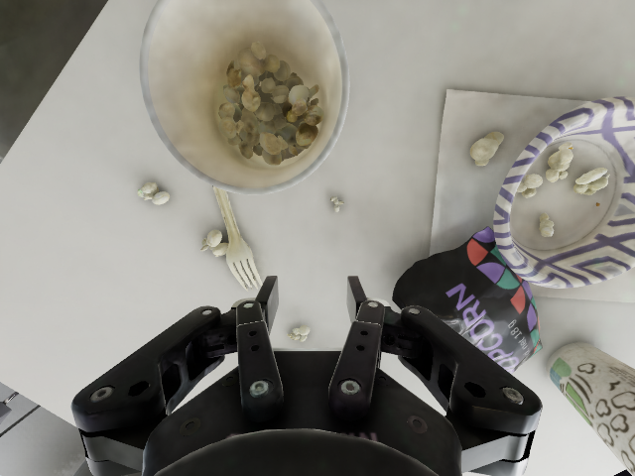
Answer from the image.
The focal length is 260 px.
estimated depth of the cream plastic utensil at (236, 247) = 241 mm
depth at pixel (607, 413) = 227 mm
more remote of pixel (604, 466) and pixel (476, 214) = pixel (604, 466)
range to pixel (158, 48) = 111 mm
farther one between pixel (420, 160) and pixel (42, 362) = pixel (42, 362)
